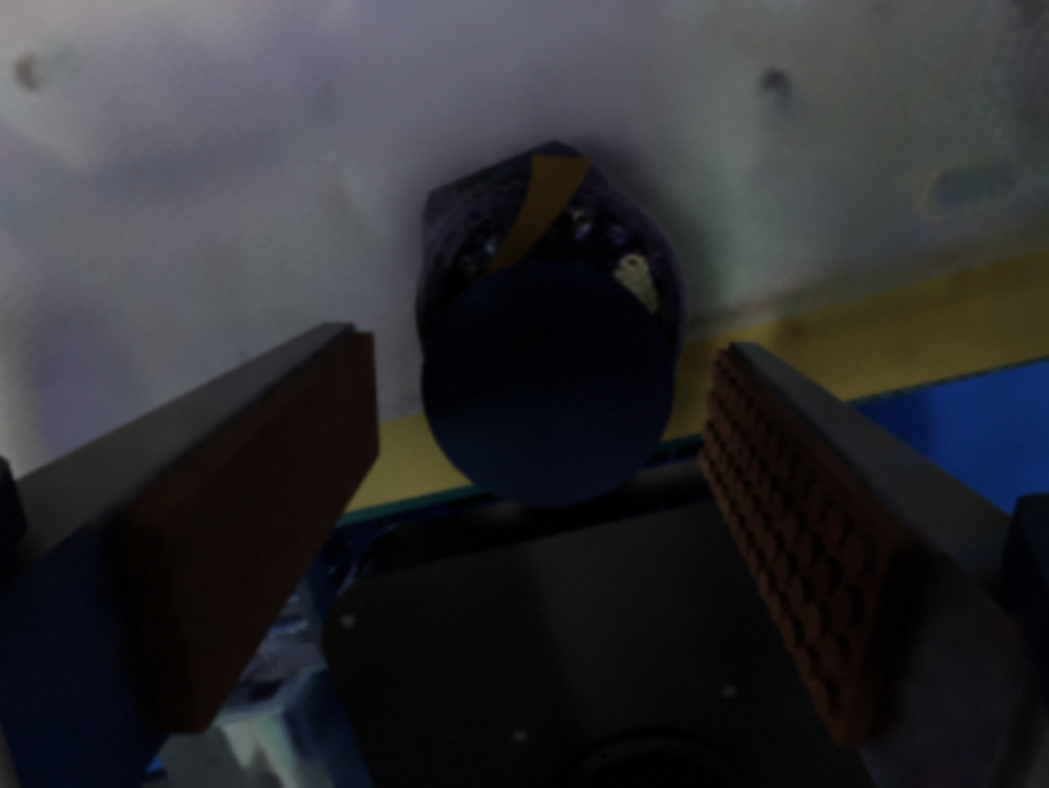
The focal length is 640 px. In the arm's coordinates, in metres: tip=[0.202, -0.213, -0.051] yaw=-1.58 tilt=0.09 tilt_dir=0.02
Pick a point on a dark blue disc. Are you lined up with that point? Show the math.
Dark blue disc: pixel (574, 358)
Going straight down, the gripper lands at: (543, 386)
Offset right in the picture ~ 0.005 m
Offset up in the picture ~ 0.005 m
Picture right, in the arm's axes = (cos(yaw), sin(yaw)) = (cos(-1.58), sin(-1.58)) = (-0.009, -1.000)
Picture up, in the arm's axes = (-sin(yaw), cos(yaw)) = (1.000, -0.009)
Move = offset right * picture right + offset up * picture up = 0.005 * (-0.009, -1.000) + 0.005 * (1.000, -0.009) = (0.005, -0.005) m
Goal = tip + move = (0.202, -0.213) + (0.005, -0.005) = (0.207, -0.218) m
Length of the move = sqrt(0.005**2 + (-0.005)**2) = 0.007 m
Lined up (within 0.02 m)? 0.007 < 0.02, so yes
